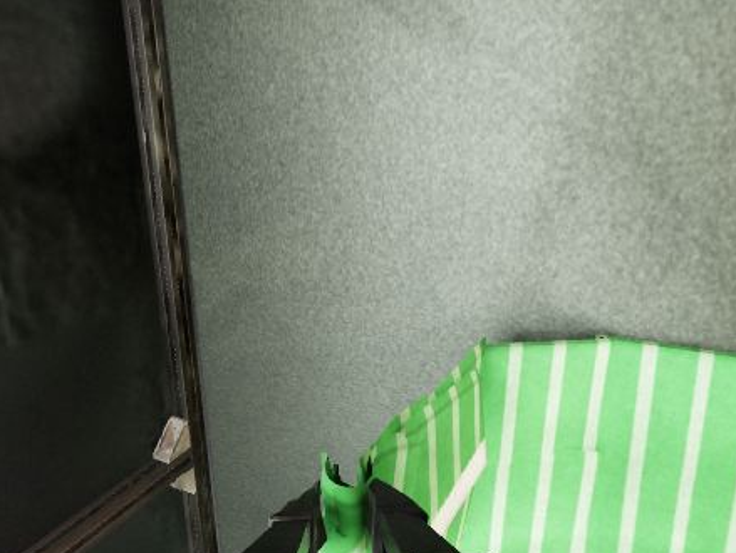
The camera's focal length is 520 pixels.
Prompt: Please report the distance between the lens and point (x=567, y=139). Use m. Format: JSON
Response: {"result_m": 0.298}

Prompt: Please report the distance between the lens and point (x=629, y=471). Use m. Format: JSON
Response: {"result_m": 0.328}

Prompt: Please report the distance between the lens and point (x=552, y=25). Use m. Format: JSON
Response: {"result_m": 0.286}

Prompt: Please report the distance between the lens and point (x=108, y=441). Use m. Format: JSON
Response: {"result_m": 0.416}

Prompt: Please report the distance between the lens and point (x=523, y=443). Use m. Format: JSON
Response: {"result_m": 0.327}

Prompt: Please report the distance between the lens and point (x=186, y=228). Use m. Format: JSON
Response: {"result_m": 0.437}

